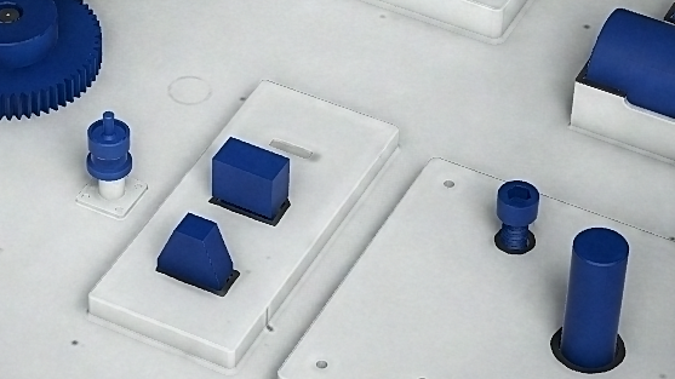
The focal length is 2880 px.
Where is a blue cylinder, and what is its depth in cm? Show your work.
Location: (585, 345)
Opposite edges: (567, 294), (621, 301)
Size in the image = √((621 - 567)² + (301 - 294)²) = 54 px
True size ≈ 1.6 cm
Depth = focal length × true size / size in the image = 2880 × 1.6 / 54 = 85.3 cm
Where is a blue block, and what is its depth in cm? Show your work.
Location: (253, 178)
Opposite edges: (212, 164), (288, 192)
Size in the image = √((288 - 212)² + (192 - 164)²) = 81 px
True size ≈ 2.6 cm
Depth = focal length × true size / size in the image = 2880 × 2.6 / 81 = 92.4 cm
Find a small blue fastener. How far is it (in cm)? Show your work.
Location: (520, 207)
Opposite edges: (513, 249), (519, 180)
Size in the image = √((519 - 513)² + (249 - 180)²) = 69 px
True size ≈ 2.2 cm
Depth = focal length × true size / size in the image = 2880 × 2.2 / 69 = 91.8 cm
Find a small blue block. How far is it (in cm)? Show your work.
Location: (213, 263)
Opposite edges: (169, 238), (232, 262)
Size in the image = √((232 - 169)² + (262 - 238)²) = 67 px
True size ≈ 2.2 cm
Depth = focal length × true size / size in the image = 2880 × 2.2 / 67 = 94.6 cm
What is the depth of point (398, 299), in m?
0.88
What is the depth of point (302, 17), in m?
0.99
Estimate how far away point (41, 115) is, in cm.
95.3
